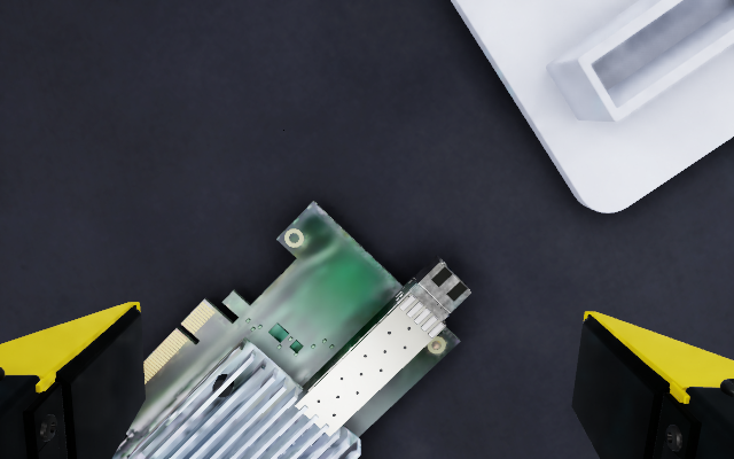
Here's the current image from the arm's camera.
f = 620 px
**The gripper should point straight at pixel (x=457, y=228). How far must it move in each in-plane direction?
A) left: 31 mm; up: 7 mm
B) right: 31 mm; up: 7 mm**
B

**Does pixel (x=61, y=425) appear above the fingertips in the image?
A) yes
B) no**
B

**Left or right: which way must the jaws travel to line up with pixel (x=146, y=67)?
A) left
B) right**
A

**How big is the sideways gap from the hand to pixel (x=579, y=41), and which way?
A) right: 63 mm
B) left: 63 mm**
A

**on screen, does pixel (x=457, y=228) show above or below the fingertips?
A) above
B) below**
A

